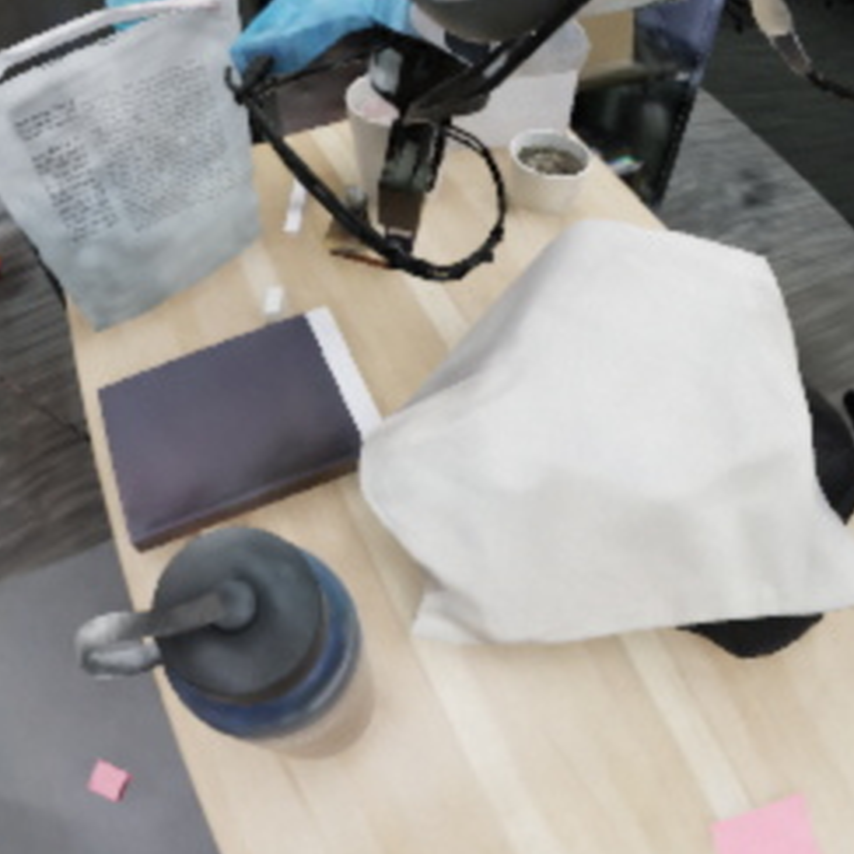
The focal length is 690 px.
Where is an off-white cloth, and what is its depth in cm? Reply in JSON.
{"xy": [568, 404], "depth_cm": 38.2}
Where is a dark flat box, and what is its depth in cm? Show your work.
Position in the image: (260, 400)
Opposite edges: (116, 472), (362, 378)
Span in pixels = √((362 − 116)² + (472 − 378)²) = 263 px
True span ≈ 20.7 cm
Depth = focal length × true span ÷ span in pixels = 690 × 20.7 ÷ 263 = 54.3 cm
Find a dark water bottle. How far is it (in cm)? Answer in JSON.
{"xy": [218, 638], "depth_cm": 24.7}
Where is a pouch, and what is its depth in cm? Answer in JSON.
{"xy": [134, 187], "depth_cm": 48.4}
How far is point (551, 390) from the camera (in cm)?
38.3
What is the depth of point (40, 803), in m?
1.262
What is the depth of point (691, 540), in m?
0.376
